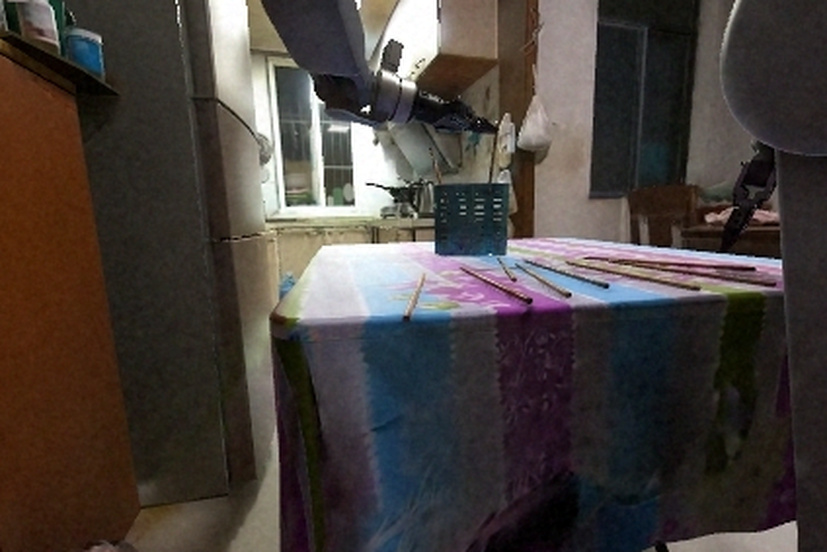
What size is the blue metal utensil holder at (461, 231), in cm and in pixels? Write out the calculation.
True span ≈ 14.1 cm
Edge pixels: (472, 183), (472, 256)
Apparent span = 256 - 183 = 73 px
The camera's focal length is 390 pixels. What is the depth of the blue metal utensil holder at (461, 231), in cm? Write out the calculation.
Distance = focal length × true span / apparent span = 390 × 14.1 / 73 = 75.3 cm
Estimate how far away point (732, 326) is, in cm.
40.0
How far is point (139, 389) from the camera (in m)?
1.024
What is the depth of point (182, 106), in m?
0.948
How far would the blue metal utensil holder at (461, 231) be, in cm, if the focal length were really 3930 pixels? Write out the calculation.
Distance = focal length × true span / apparent span = 3930 × 14.1 / 73 = 759.1 cm
